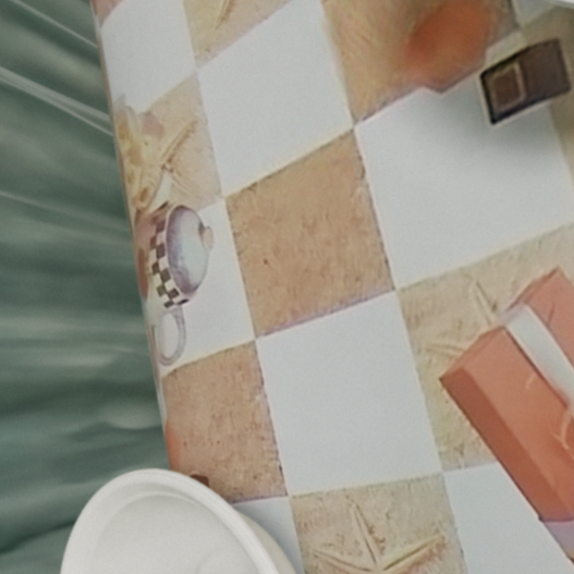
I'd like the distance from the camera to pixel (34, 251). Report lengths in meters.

0.670 meters

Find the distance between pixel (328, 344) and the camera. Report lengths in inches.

8.3 inches

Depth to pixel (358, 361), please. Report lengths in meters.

0.202 meters

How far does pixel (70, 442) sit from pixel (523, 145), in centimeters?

65.4 centimeters

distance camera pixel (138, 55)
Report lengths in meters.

0.309 meters

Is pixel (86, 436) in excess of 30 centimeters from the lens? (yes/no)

yes

